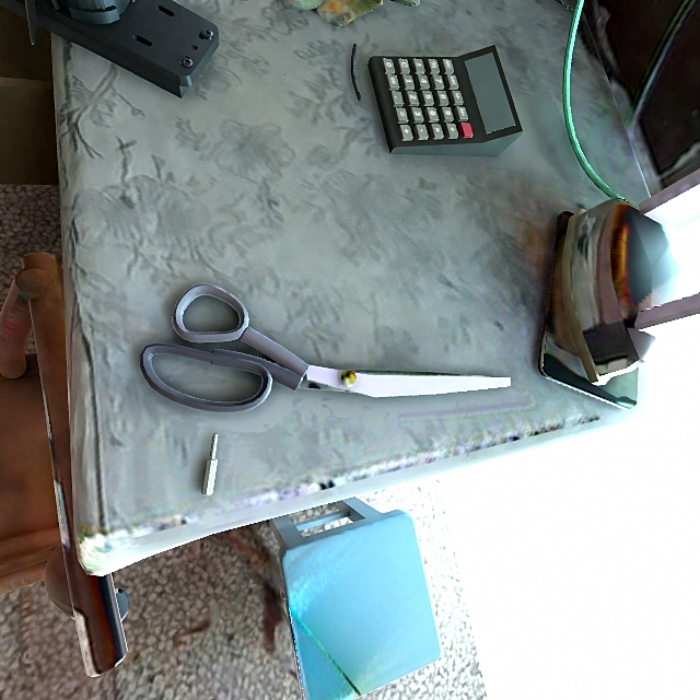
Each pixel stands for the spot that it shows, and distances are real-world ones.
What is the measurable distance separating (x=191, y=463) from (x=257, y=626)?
1.000m

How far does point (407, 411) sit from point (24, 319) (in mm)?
443

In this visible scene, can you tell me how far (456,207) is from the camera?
0.404 m

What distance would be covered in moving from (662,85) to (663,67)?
0.023 meters

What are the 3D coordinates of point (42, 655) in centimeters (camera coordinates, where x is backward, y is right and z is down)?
(-87.4, -71.8, 71.3)

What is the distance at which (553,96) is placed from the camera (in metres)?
0.494

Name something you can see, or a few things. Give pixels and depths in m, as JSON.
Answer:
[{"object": "black calculator", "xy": [440, 102], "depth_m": 0.403}, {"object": "steam iron", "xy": [613, 242], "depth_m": 0.371}, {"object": "small off-white rod", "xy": [206, 481], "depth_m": 0.269}, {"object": "tailor shears", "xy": [435, 384], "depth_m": 0.336}, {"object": "green hose", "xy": [572, 34], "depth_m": 0.426}, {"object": "iron rest plate", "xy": [563, 366], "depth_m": 0.386}]

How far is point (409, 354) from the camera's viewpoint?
0.348 meters

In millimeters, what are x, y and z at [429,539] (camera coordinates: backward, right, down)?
(-1201, 254, 609)

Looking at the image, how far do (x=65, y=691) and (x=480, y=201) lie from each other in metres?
1.335

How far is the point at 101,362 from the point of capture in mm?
274

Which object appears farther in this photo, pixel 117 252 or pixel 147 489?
pixel 117 252

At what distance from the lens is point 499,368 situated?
373 millimetres

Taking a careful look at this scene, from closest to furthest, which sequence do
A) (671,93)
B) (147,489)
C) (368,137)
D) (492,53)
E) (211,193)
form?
(147,489)
(211,193)
(368,137)
(492,53)
(671,93)

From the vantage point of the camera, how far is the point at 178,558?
3.261 feet

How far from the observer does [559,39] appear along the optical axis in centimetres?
52.6

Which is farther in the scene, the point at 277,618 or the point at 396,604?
the point at 277,618

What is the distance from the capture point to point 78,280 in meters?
0.284
